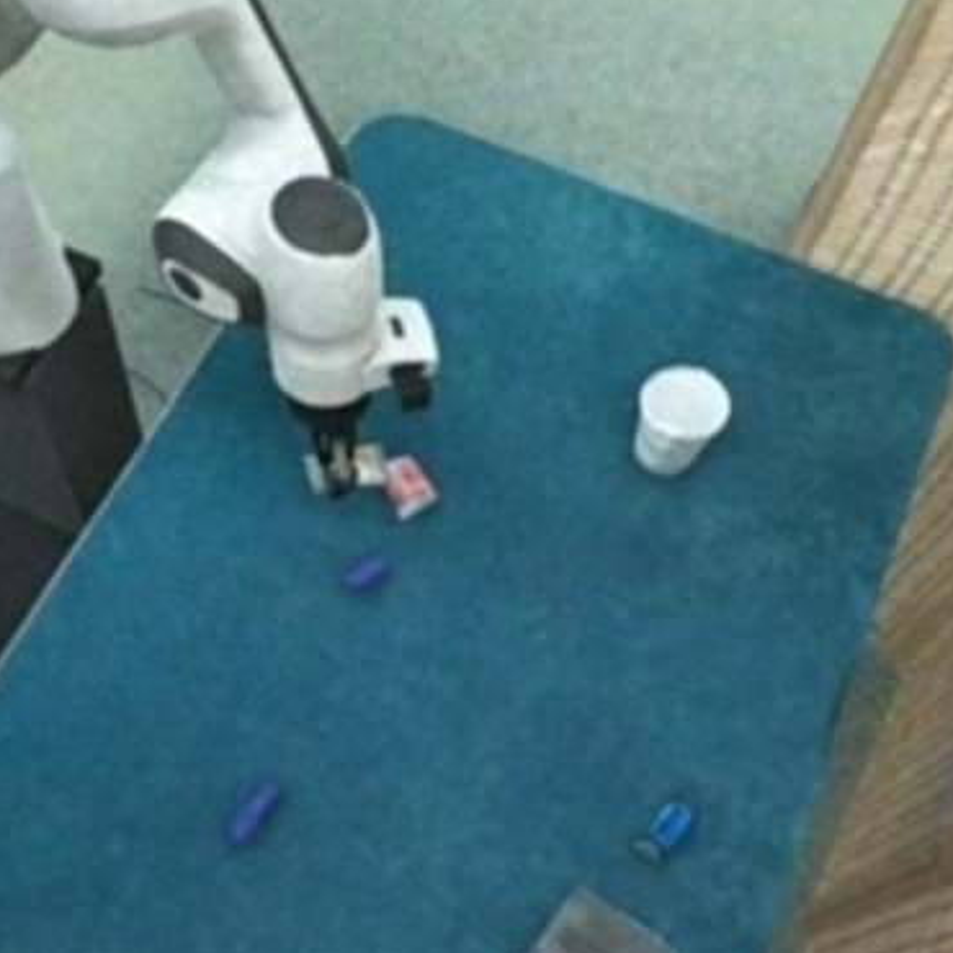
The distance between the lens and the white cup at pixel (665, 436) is 119.1cm.
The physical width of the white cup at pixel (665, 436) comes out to 10.7cm.
